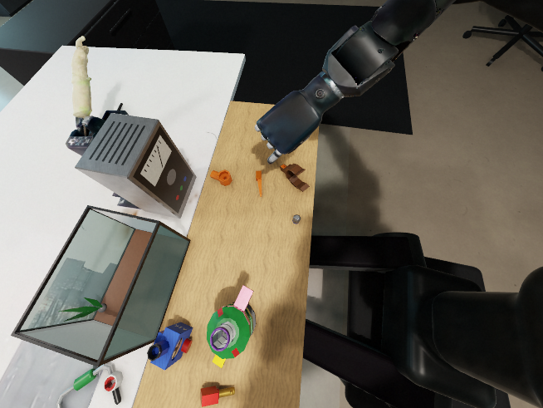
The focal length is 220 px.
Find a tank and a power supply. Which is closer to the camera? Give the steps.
Tank: at (105, 290), depth: about 46.0 cm
Power supply: at (143, 144), depth: about 36.3 cm
Compare the depths: 36.3 < 46.0
Answer: power supply
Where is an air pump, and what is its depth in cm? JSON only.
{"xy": [163, 348], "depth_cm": 34.0}
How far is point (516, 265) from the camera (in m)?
1.09
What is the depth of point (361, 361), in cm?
52.4
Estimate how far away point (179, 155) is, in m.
0.48
